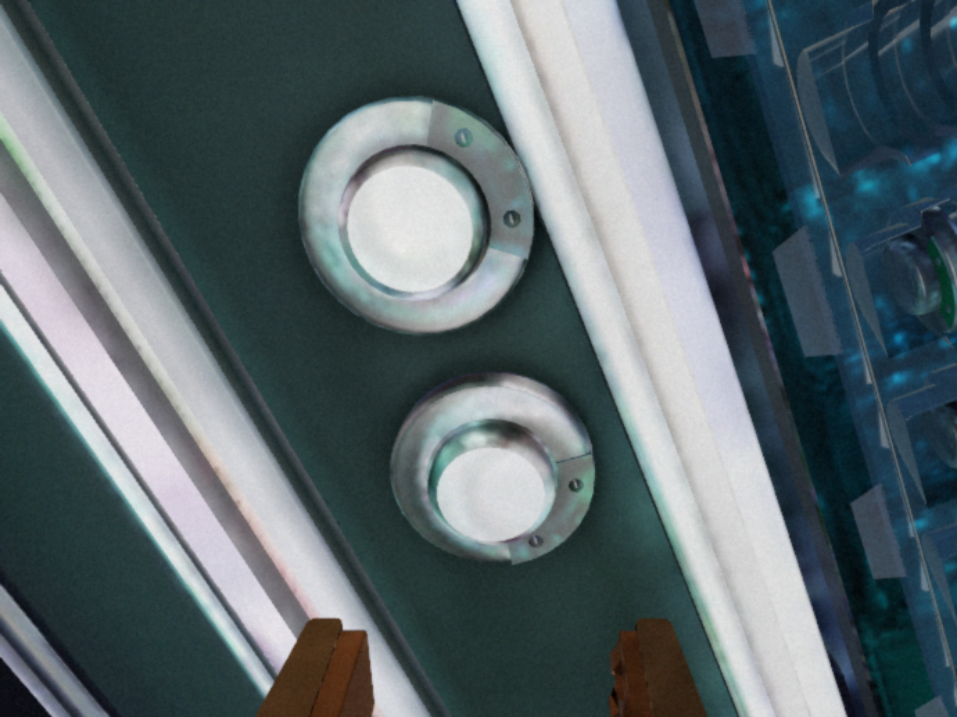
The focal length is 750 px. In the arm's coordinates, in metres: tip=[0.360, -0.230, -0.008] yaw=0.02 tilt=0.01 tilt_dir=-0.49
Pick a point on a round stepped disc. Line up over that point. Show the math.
Round stepped disc: at (935, 275)
Spot straight below the gripper: (498, 540)
Error right in the picture ≈ 0.102 m
Error up in the picture ≈ 0.025 m
Picture right, in the arm's axes = (cos(yaw), sin(yaw)) = (cos(0.02), sin(0.02)) = (1.000, 0.020)
Picture up, in the arm's axes = (-sin(yaw), cos(yaw)) = (-0.020, 1.000)
Move = error right × picture right + error up × picture up = 0.102 × (1.000, 0.020) + 0.025 × (-0.020, 1.000) = (0.101, 0.027) m
New position = tip + move = (0.360, -0.230) + (0.101, 0.027) = (0.461, -0.203) m
Length of the move = √(0.101² + 0.027²) = 0.105 m
Lined up already (within 0.02 m)? 0.105 ≥ 0.02, so no
